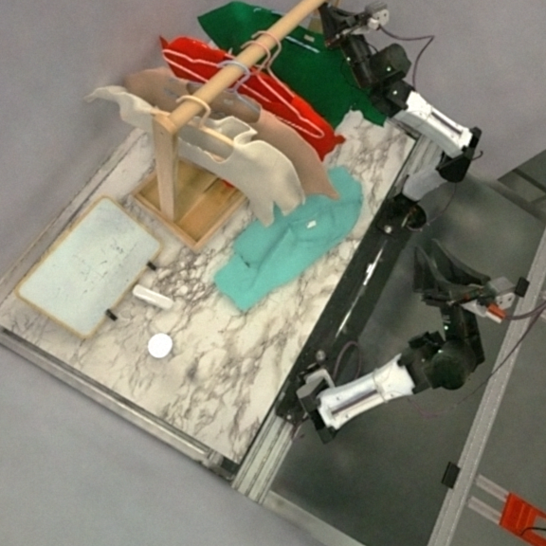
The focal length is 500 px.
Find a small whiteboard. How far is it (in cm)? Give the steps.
Position in the image: (118, 244)
Opposite edges: (57, 241), (122, 297)
Size in the image = √((122 − 57)² + (297 − 241)²) = 86 px
Actual size ≈ 21.1 cm
Distance from the camera = focal length × actual size / size in the image = 500 × 21.1 / 86 = 122.7 cm
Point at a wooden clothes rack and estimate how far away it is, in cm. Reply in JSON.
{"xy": [186, 193], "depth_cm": 140.7}
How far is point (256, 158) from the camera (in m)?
1.040
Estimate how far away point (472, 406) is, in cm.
145.3
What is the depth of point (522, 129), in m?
1.484
